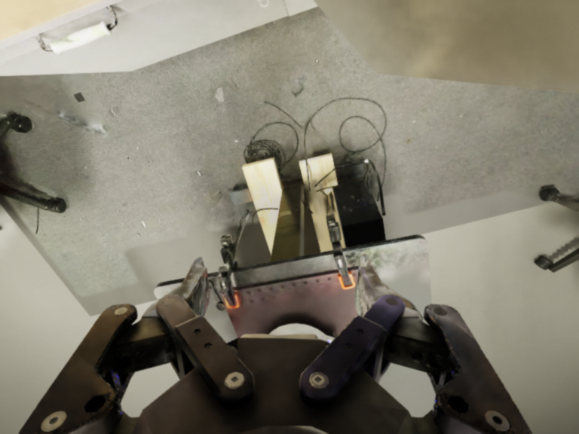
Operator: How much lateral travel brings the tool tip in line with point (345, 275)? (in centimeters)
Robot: Right 11.3 cm
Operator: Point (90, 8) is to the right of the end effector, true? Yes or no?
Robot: No
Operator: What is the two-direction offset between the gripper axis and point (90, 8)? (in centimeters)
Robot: Left 24.8 cm; up 20.1 cm
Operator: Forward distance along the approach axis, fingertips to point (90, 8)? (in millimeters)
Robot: 288 mm
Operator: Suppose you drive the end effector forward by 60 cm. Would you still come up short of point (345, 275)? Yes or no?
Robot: No
